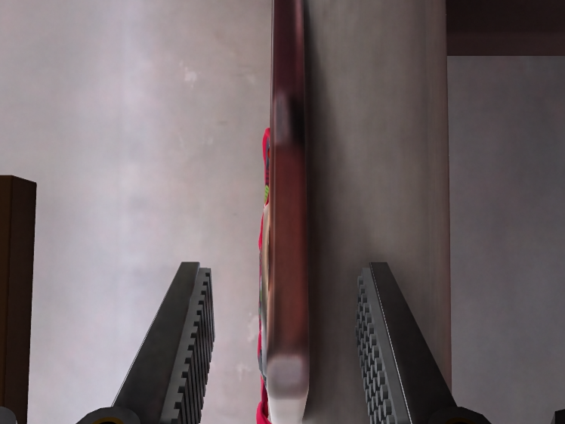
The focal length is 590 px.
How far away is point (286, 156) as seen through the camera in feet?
0.542

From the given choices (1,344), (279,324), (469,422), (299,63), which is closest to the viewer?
(469,422)

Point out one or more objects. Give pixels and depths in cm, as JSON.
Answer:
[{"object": "phone", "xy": [288, 407], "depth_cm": 15.7}]

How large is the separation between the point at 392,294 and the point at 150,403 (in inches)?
2.40

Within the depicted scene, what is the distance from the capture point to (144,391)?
0.109 meters

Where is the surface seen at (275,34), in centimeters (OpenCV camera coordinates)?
(-0.2, -5.6, 18.6)

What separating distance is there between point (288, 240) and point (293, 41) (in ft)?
0.220

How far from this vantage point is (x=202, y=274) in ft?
0.487

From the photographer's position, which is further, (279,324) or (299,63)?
(299,63)

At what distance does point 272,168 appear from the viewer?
16.4 centimetres

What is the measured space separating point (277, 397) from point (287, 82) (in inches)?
3.54

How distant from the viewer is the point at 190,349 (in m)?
0.124

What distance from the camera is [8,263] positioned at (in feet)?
2.539

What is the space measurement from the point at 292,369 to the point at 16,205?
746mm

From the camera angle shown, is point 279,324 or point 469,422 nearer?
point 469,422

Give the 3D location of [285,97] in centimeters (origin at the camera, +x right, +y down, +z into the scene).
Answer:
(0.1, -3.4, 17.4)

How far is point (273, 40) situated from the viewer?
0.185 meters

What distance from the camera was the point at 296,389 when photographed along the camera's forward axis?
0.142 meters
